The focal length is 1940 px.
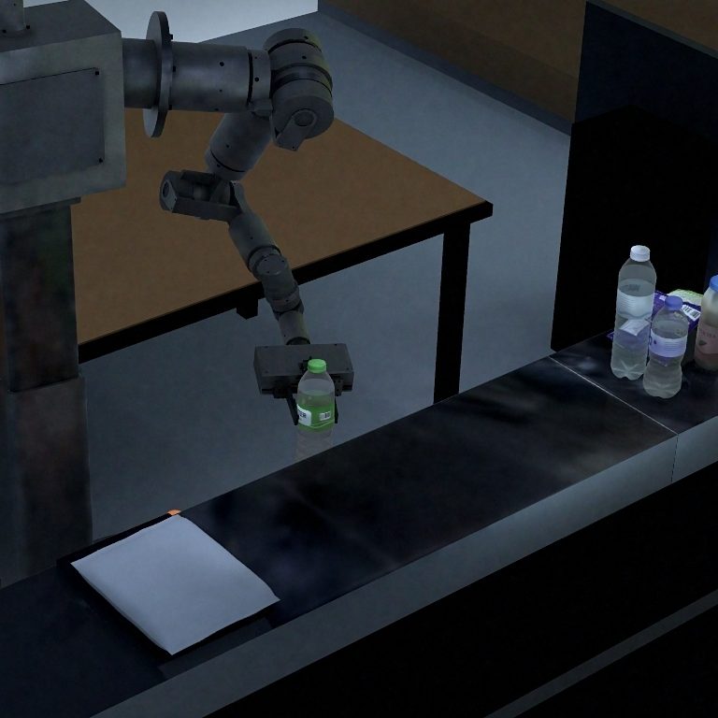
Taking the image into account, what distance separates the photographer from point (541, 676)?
3.266 m

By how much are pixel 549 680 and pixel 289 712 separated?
60.1cm

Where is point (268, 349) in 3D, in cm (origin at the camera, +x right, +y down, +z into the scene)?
(-16.0, -1.7, 343.1)

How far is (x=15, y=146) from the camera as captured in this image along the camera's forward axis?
3.222 meters

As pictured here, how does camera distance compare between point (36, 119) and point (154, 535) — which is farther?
point (36, 119)

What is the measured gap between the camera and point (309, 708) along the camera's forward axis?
2.890 meters

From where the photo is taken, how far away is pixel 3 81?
3159 millimetres

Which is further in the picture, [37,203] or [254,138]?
[254,138]

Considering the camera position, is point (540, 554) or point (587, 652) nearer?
point (540, 554)

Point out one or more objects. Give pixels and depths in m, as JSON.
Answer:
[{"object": "small clear water bottle", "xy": [664, 327], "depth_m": 3.224}]

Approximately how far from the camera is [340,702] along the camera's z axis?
2.933m

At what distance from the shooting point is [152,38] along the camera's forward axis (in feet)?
11.061

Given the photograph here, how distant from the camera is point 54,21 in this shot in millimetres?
3252

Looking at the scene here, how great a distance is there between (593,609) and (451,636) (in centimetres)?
34.4

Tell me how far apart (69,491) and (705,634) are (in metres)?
1.211

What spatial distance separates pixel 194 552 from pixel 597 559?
2.497 ft

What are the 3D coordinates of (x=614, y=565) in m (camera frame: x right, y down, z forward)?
(0.431, 0.347, 3.263)

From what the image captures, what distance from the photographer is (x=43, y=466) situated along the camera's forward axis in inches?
141.00
